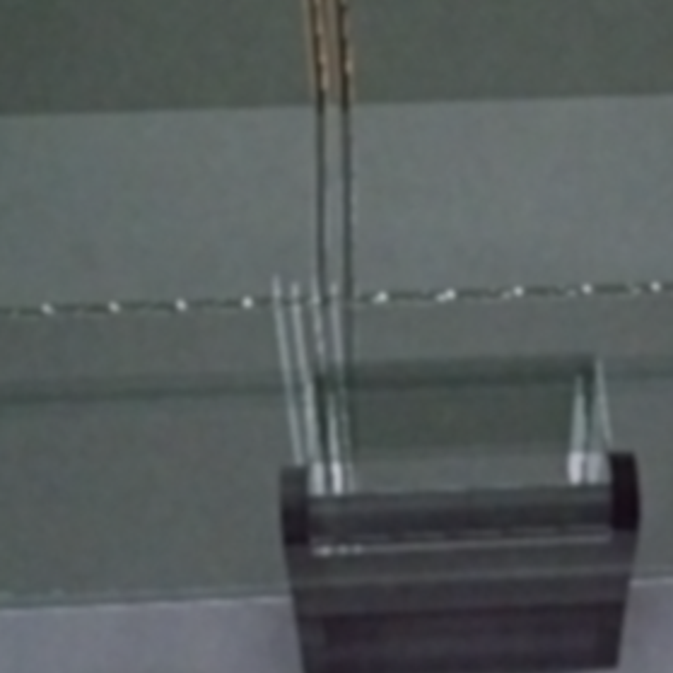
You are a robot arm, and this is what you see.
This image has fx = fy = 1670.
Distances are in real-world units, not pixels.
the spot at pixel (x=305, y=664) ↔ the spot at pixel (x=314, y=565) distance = 1.5 cm.
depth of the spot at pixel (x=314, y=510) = 11.9 cm.
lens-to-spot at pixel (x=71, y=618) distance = 14.9 cm.
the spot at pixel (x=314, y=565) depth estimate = 12.2 cm.
